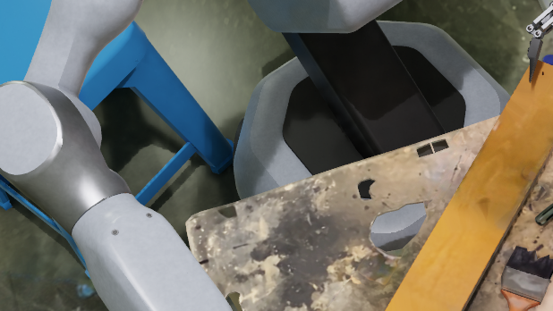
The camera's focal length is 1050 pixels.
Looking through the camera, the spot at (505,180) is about 1.38 meters away.
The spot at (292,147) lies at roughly 1.92 meters from the camera.
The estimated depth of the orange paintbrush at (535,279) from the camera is 1.31 meters.
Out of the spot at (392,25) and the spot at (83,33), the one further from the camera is the spot at (392,25).
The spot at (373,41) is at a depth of 1.78 meters.
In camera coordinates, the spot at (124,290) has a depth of 0.96 meters.
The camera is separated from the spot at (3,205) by 2.35 meters.
